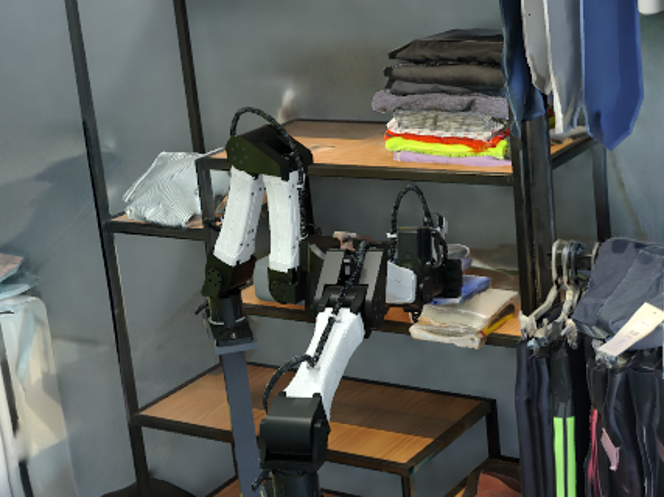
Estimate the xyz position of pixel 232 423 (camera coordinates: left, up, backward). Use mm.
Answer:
(189, -332, -2783)

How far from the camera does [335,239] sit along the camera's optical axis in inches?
100.17

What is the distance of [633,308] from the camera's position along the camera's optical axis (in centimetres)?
227.6

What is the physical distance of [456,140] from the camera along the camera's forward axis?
260.8 cm

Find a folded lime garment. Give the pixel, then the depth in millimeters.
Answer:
(398, 145), 2689 millimeters

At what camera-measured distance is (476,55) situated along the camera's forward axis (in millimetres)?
2571

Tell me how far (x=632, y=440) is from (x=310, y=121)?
1.072 m

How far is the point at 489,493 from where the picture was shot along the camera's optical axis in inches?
110.67

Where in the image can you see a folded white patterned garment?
(490, 135)

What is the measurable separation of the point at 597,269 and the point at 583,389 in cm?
23.1

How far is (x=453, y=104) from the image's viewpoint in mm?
2599

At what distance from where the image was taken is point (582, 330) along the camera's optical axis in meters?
2.368

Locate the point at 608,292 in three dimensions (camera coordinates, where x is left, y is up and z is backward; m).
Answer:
(-0.445, -0.071, -2.352)

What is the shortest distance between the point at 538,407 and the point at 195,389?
1.092 meters

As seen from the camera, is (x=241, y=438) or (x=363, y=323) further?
(x=241, y=438)

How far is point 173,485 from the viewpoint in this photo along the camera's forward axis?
3.707 meters

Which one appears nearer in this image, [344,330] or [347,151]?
[344,330]

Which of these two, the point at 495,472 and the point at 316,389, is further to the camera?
the point at 495,472

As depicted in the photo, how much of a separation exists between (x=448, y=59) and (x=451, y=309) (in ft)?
1.461

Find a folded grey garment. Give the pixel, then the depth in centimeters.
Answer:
[387, 101], 267.3 centimeters
